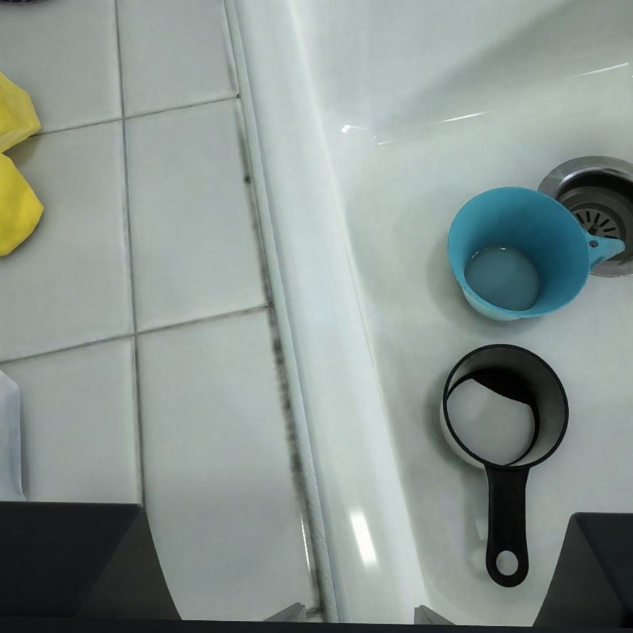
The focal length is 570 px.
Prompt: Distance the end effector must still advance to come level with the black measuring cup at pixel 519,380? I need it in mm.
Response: 260 mm

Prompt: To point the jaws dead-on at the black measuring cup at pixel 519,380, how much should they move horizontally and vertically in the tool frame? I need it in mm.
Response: 110 mm to the right, 80 mm down

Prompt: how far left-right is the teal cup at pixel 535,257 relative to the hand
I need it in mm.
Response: 130 mm to the right

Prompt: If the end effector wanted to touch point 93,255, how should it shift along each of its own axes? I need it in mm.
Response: 117 mm to the left, 54 mm up, 128 mm forward

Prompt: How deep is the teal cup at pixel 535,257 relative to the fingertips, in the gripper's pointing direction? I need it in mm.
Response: 317 mm

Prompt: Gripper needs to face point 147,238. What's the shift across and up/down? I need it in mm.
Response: 95 mm to the left, 60 mm up

